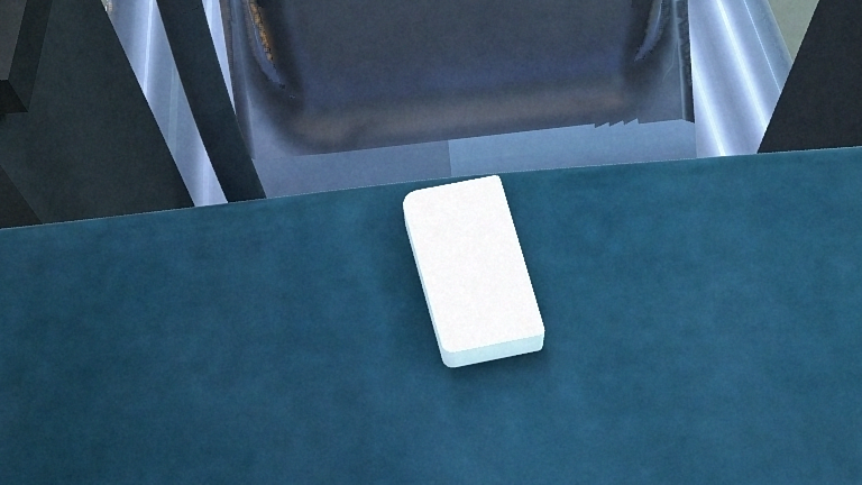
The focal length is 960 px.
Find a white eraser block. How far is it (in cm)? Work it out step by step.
Pixel: (466, 232)
Edge pixels: (449, 184), (497, 359)
Apparent size = √((497 - 449)² + (359 - 184)²) = 181 px
True size ≈ 5.7 cm
Distance = focal length × true size / apparent size = 960 × 5.7 / 181 = 30.2 cm
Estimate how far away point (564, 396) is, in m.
0.271
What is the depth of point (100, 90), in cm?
45.7
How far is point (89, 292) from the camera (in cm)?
29.5
